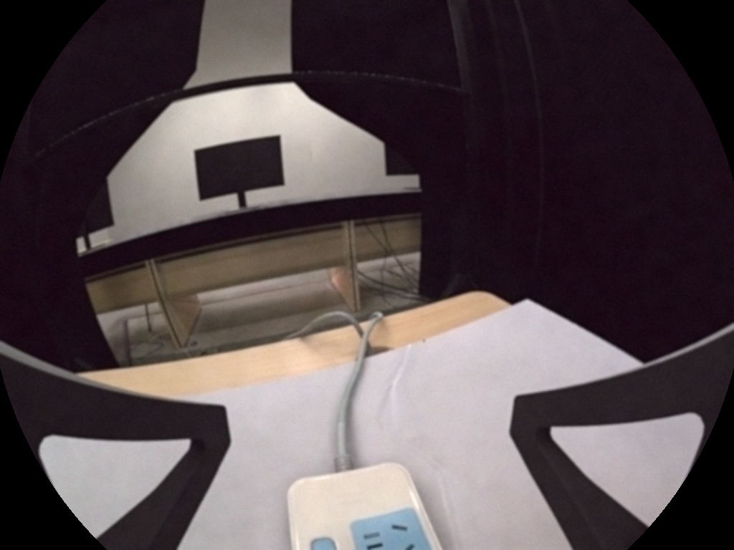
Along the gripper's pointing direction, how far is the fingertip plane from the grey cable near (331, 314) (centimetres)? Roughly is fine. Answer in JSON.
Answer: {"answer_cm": 25}
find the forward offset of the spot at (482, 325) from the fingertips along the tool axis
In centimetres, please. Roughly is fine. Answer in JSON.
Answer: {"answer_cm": 24}
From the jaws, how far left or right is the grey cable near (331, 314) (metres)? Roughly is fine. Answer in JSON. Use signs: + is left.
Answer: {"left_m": 0.04}
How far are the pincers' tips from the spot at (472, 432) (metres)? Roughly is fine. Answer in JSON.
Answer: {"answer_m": 0.15}
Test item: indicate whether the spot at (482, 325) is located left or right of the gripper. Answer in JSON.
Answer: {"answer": "right"}
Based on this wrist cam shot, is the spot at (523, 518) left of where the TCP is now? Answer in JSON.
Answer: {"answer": false}
